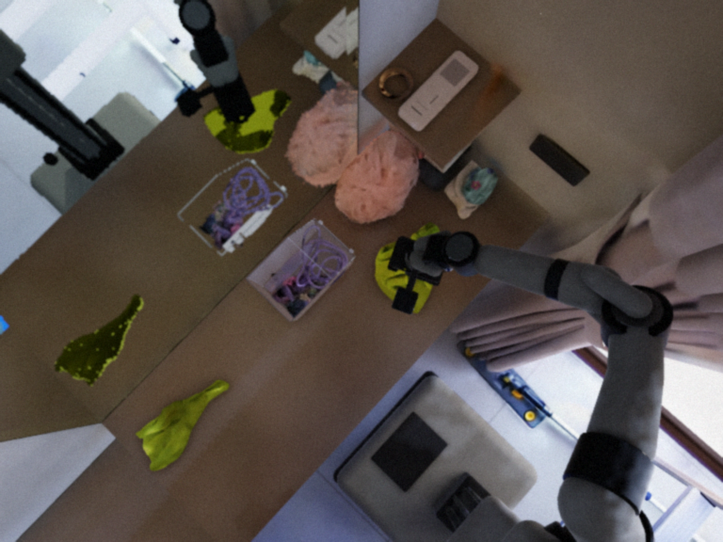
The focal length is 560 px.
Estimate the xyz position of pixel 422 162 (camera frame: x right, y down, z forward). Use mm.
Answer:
(135, -242, 1245)

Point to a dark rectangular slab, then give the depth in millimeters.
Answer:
(544, 143), 1047 millimeters

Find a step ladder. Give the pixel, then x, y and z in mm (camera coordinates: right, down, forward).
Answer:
(690, 522), at (889, 680, 1508)

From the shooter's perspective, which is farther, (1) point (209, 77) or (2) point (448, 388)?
(2) point (448, 388)

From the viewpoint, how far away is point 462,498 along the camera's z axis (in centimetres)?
161.4

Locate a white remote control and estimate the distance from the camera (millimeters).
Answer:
(429, 102), 958 millimeters

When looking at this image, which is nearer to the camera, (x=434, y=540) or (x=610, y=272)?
(x=610, y=272)

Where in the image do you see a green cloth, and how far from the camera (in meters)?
[163, 442], 1.144 meters

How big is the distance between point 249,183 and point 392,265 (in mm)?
339

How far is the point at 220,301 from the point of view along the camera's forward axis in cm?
122.5

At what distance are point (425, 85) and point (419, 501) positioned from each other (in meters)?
1.29

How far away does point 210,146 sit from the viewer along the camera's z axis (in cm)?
70.3

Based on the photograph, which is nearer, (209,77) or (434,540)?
(209,77)

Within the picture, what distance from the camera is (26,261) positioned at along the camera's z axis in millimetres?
577

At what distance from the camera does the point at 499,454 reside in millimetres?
1758

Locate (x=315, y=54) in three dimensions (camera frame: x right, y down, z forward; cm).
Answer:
(-6.1, -29.0, 74.6)

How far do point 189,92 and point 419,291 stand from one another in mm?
720

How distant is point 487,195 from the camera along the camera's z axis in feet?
4.07

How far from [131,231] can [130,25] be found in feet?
0.99

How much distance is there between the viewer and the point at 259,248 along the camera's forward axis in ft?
3.85

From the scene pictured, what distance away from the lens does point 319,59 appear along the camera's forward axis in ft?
2.52
